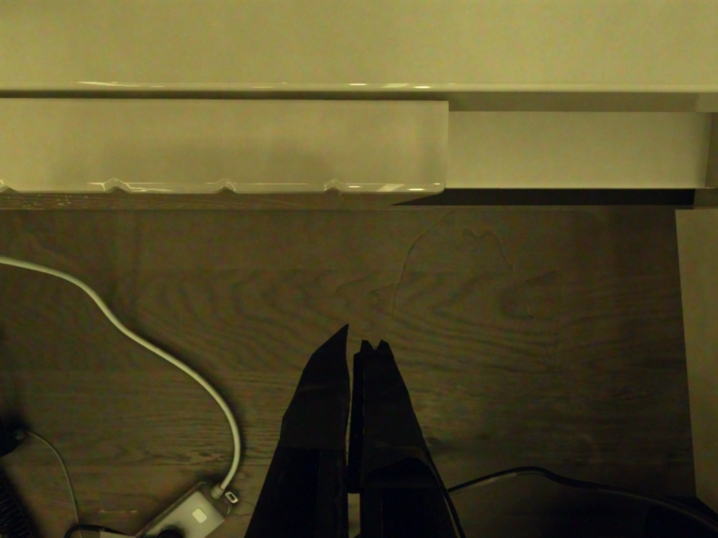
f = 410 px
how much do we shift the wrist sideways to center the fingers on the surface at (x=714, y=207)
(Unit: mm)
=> Close to 305mm right.
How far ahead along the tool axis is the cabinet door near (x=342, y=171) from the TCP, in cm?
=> 1.1cm or so.
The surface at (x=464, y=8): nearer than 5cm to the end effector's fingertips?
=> no
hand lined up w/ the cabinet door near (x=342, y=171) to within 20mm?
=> no
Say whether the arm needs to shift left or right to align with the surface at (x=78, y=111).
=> For the surface at (x=78, y=111), it's left.
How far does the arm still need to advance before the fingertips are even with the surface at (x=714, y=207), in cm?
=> Roughly 25.1cm.
